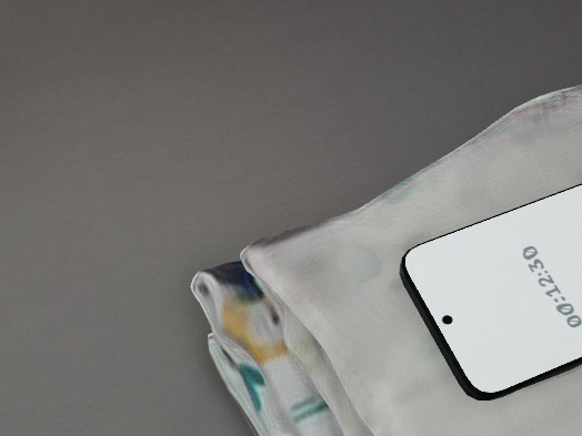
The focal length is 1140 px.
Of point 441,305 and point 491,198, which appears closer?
point 441,305

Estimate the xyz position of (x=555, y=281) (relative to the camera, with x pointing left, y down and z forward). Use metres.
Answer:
(-0.106, 0.025, 0.455)

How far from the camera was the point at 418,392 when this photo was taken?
43.9 centimetres

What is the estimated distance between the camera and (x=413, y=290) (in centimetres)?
45.0

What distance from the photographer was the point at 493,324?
0.443 m

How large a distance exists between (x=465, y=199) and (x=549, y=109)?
0.247ft

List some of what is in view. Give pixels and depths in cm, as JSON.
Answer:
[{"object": "smartphone", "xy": [533, 275], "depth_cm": 45.6}]

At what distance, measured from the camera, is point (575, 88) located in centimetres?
54.0

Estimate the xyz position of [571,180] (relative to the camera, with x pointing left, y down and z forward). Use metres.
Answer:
(-0.121, -0.016, 0.491)

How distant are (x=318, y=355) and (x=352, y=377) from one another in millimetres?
33

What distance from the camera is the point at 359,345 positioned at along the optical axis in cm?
44.8

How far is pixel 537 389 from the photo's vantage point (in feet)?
1.430

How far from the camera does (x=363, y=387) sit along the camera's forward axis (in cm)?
44.0

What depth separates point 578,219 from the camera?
47.1cm

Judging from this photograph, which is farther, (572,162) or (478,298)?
(572,162)

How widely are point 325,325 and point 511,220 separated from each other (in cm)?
9.0

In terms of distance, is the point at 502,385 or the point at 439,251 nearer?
the point at 502,385

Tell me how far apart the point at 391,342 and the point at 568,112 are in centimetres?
14.6
